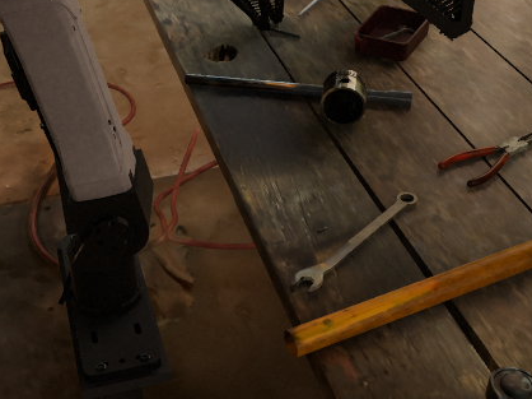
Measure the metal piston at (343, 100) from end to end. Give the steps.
Actual size ≈ 6.9 cm
Endpoints: (343, 70), (343, 125)
Size in pixels = 125 - 70 = 55 px
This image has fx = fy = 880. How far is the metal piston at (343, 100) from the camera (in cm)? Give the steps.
Distance from the camera = focal length × actual size / size in pixels = 880 × 6.9 / 55 = 110.4 cm
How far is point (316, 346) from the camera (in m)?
0.778
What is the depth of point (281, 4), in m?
1.316
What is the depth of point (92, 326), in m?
0.813
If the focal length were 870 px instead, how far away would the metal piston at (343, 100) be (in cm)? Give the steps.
Distance from the camera = focal length × actual size / size in pixels = 870 × 6.9 / 55 = 109.1 cm
